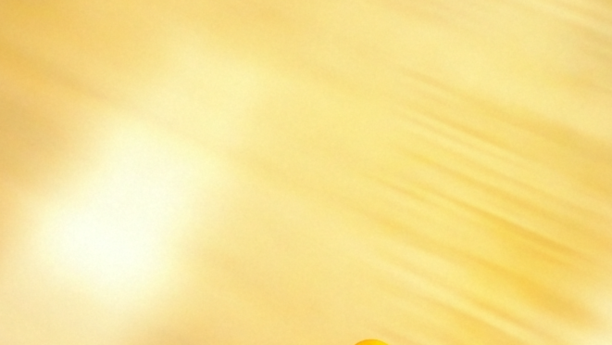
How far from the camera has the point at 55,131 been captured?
0.298 meters

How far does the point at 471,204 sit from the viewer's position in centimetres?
27.2

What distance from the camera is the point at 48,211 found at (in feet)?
0.924

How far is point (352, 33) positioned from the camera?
311mm

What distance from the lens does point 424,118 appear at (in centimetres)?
29.0

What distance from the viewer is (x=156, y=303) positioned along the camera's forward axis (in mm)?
262

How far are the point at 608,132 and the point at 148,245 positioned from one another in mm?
168

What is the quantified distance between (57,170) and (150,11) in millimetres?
75

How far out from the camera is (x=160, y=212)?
10.96 inches

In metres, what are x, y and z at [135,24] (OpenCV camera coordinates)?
(-0.066, -0.057, 0.319)

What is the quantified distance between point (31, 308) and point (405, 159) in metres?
0.136

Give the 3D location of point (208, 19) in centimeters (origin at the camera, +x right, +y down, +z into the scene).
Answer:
(-3.8, -6.0, 31.9)

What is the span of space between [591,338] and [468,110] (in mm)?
93

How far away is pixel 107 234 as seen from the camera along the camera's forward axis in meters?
0.276

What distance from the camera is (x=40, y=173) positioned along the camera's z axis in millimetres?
289

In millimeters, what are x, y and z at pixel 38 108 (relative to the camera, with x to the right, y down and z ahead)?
(-99, -23, 303)

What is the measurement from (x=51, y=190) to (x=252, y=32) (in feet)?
0.314

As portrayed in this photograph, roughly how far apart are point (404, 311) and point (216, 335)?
6.1cm
